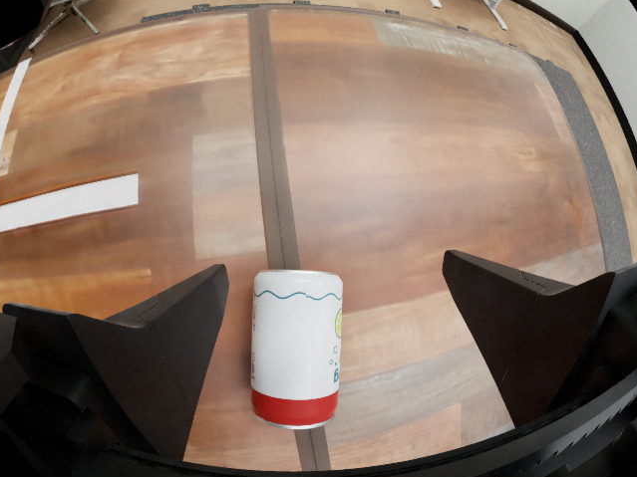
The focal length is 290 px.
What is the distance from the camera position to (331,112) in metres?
0.230

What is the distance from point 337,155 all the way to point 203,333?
0.176m

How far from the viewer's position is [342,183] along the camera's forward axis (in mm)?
220

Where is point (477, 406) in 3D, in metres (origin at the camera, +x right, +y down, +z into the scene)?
(0.144, 0.154, 0.209)

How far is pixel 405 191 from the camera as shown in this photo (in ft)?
0.753

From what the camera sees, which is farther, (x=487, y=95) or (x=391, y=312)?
(x=487, y=95)

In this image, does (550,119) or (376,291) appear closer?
(376,291)

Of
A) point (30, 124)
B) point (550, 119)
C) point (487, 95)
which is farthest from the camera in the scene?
point (550, 119)

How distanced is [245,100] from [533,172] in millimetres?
316

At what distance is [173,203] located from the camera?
7.64 inches

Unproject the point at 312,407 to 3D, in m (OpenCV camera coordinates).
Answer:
(-0.003, 0.090, 0.138)

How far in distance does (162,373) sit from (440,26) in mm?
431

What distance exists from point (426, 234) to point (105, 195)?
0.257 meters

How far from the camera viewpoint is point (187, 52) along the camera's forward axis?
21.7cm

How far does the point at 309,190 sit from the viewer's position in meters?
0.215

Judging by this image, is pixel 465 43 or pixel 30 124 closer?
pixel 30 124

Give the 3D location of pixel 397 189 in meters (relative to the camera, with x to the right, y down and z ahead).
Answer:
(0.064, -0.039, 0.228)

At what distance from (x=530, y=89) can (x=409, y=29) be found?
204mm

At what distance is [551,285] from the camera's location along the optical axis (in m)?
0.063

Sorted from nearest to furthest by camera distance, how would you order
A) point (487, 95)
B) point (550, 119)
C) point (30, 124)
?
point (30, 124), point (487, 95), point (550, 119)

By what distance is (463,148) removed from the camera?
0.251 metres

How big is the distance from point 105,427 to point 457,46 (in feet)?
1.417

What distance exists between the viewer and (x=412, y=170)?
0.234m
